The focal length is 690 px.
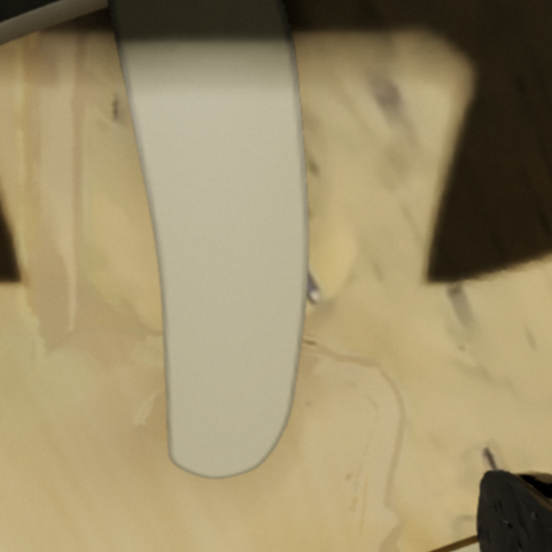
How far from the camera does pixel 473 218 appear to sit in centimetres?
9.8

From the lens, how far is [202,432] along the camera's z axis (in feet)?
0.391

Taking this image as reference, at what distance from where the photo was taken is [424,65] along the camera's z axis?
3.38 inches

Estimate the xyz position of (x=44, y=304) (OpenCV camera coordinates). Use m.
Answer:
(-0.036, 0.004, 0.106)

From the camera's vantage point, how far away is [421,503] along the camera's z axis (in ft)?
0.438

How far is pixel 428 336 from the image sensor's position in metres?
0.110

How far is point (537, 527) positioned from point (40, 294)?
7.7 centimetres

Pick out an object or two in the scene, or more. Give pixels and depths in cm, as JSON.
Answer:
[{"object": "curved off-white strip", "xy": [242, 326], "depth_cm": 10.7}]

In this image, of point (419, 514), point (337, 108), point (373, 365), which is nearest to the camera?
point (337, 108)

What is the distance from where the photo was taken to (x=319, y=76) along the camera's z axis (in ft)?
0.284

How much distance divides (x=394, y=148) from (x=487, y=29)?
0.060 feet

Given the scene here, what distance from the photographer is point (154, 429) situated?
0.122 meters

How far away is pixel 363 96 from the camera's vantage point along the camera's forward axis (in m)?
0.088

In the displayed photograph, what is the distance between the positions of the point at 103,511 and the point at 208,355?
0.047 meters

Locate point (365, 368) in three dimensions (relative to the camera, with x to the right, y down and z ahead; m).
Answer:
(0.015, 0.015, 0.114)

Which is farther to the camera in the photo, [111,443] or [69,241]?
[111,443]

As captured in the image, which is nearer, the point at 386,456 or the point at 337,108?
the point at 337,108
